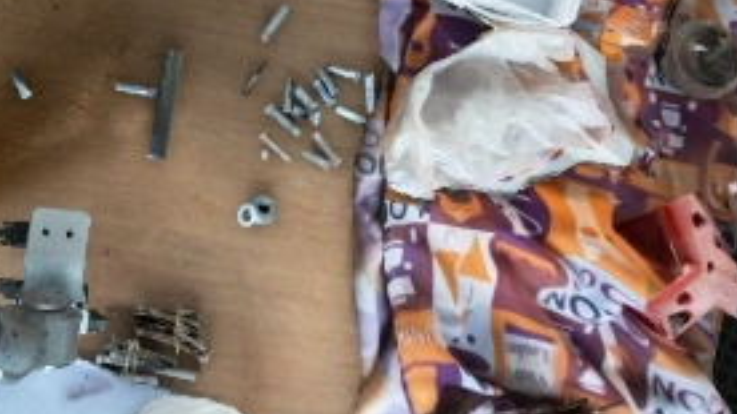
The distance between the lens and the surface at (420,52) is 1.37 metres.
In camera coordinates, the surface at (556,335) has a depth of 1.31 metres.
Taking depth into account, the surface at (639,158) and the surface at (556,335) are 0.25 metres apart.
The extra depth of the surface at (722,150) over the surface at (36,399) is 0.25 metres.
